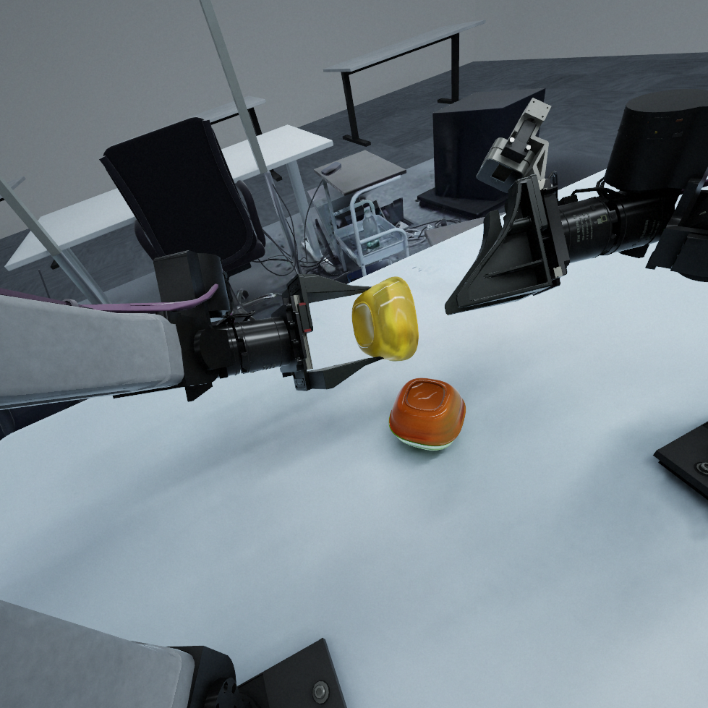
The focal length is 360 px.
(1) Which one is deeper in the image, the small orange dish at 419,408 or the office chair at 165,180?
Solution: The office chair.
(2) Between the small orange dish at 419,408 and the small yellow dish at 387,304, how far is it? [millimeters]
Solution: Roughly 146 mm.
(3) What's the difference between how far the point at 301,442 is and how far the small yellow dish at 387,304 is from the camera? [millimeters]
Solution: Roughly 162 mm.
